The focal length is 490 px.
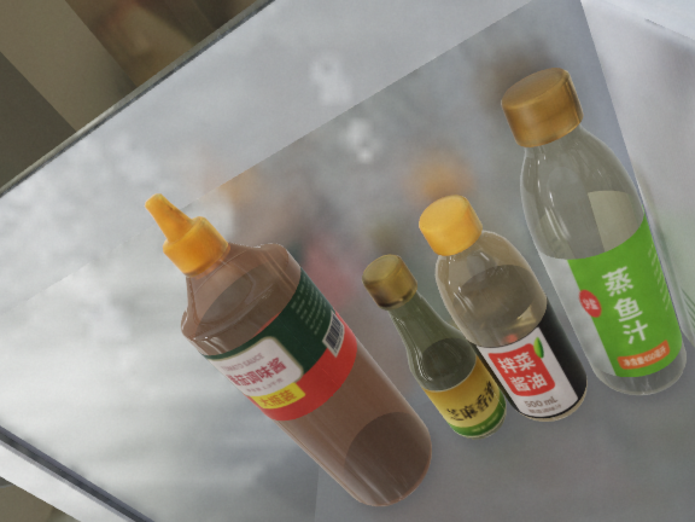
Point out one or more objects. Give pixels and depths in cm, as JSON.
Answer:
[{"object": "large sauce bottle", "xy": [364, 447], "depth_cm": 33.8}, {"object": "small dark bottle", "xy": [451, 363], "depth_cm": 33.4}, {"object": "orange capped bottle", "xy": [496, 294], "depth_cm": 28.9}]

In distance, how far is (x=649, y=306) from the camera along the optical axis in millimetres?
288

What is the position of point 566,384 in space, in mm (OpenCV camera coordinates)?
(151, 86, 335)

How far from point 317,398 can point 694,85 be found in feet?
0.812

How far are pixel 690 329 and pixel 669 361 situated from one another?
0.99 inches

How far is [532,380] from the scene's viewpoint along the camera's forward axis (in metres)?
0.326

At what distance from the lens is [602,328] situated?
11.86 inches

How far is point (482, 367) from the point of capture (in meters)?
0.353

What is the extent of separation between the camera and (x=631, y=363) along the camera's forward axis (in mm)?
313

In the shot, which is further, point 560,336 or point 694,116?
point 560,336

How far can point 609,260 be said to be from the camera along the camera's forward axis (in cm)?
26.7

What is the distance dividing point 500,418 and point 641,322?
12.8 cm

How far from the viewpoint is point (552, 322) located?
1.036 feet

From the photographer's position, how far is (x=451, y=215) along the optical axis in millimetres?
278

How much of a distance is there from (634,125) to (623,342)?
0.466 ft

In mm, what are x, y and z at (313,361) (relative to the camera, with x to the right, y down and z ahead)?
(-22, 62, 300)

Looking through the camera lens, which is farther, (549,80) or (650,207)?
(650,207)

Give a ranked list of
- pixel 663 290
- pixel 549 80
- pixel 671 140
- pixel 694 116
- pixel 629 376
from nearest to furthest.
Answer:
pixel 694 116
pixel 671 140
pixel 549 80
pixel 663 290
pixel 629 376
